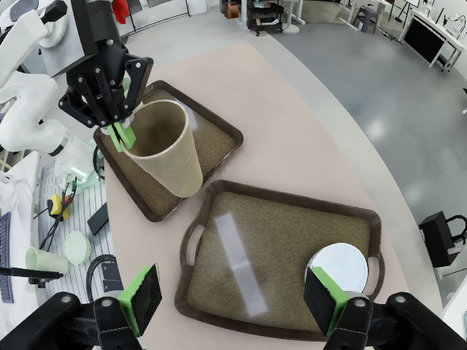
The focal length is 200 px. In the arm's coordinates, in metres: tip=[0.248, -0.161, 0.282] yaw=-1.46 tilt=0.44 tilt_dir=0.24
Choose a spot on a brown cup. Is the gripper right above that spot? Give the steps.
Brown cup: pixel (174, 138)
Where the gripper would land: (241, 267)
Gap right in the picture ≈ -0.099 m
Gap up in the picture ≈ 0.186 m
Picture right, in the arm's axes = (cos(yaw), sin(yaw)) = (cos(-1.46), sin(-1.46)) = (0.111, -0.994)
Picture up, in the arm's axes = (-sin(yaw), cos(yaw)) = (0.994, 0.111)
Move = gap right · picture right + gap up · picture up = -0.099 · (0.111, -0.994) + 0.186 · (0.994, 0.111) = (0.174, 0.119) m
Goal = tip + move = (0.248, -0.161) + (0.174, 0.119) = (0.422, -0.042) m
Length of the move = √(0.174² + 0.119²) = 0.211 m
Lined up (within 0.02 m)? 0.211 ≥ 0.02, so no
